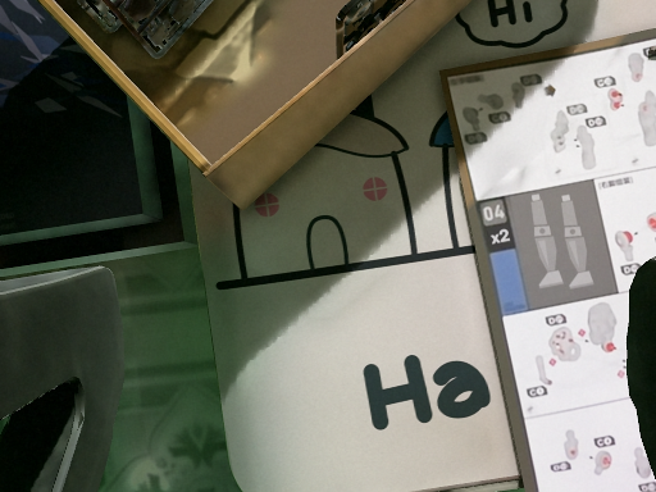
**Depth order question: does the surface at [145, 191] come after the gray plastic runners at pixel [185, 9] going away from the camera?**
Yes

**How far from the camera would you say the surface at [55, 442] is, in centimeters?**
7 centimeters

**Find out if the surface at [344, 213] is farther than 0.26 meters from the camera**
Yes

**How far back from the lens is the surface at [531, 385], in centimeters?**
38 centimeters

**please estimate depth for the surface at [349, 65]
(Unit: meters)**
0.28 meters

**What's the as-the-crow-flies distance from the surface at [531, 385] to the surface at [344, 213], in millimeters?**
136 millimeters

